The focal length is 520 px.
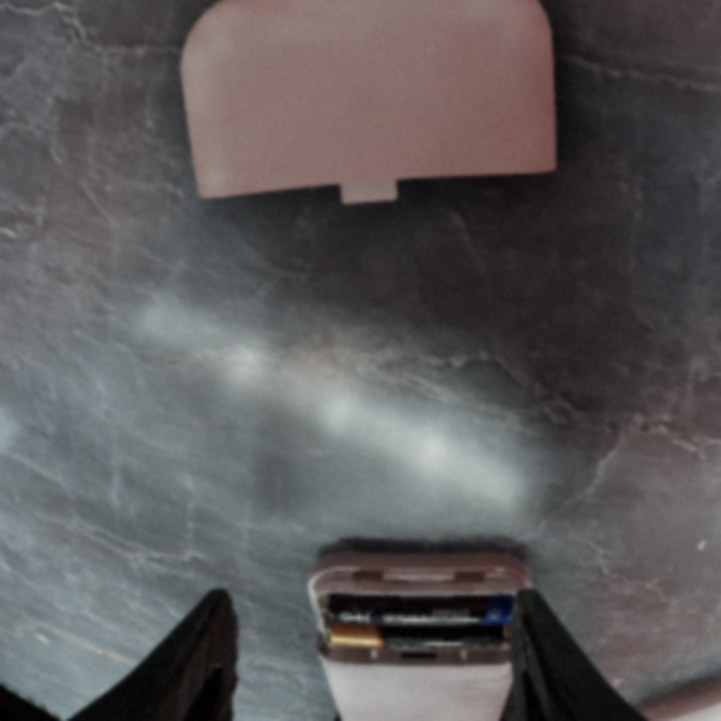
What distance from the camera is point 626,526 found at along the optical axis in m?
0.106

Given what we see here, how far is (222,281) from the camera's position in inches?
3.46

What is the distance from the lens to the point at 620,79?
0.063 meters

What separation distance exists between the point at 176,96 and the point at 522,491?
3.95 inches

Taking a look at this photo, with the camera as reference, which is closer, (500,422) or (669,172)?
(669,172)

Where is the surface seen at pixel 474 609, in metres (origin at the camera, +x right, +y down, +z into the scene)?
(0.025, 0.057, 0.106)

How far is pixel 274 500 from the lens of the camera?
0.112 m

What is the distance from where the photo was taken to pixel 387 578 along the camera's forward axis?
11.0 cm

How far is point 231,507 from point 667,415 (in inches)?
3.86

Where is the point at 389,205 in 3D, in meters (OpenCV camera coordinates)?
(0.004, -0.024, 0.078)

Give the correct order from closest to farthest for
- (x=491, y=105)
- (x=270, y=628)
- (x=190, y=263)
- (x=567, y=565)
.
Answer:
1. (x=491, y=105)
2. (x=190, y=263)
3. (x=567, y=565)
4. (x=270, y=628)

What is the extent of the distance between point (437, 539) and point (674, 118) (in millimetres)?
98

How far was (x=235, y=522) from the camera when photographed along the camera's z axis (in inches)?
4.65

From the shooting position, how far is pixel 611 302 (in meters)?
0.081

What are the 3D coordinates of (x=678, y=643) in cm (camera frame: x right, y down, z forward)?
(10.5, 9.9, 13.3)

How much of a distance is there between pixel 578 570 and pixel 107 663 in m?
0.197

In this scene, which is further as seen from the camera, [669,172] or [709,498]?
[709,498]

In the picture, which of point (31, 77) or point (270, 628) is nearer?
point (31, 77)

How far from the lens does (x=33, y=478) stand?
0.124 m

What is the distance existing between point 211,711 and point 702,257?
124 millimetres

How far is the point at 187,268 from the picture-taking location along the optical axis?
87 millimetres

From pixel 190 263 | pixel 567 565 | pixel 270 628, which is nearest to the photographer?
pixel 190 263

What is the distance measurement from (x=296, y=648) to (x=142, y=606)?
52mm
